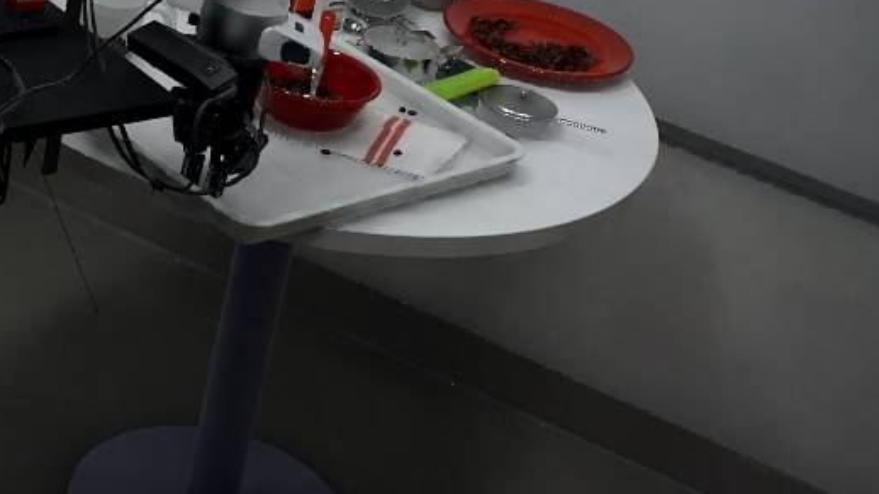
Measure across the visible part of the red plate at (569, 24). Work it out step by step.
True size ≈ 26.0 cm
Edges: (443, 13), (632, 61)
Size in pixels = √((632 - 443)² + (61 - 13)²) = 195 px
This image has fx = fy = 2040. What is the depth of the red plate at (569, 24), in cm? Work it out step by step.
Depth = focal length · true size / size in pixels = 2040 · 26.0 / 195 = 272.0 cm
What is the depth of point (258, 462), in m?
2.999
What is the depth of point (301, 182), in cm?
225.3
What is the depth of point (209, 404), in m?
2.792
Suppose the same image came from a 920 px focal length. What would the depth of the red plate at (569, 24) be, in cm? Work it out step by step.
Depth = focal length · true size / size in pixels = 920 · 26.0 / 195 = 122.7 cm
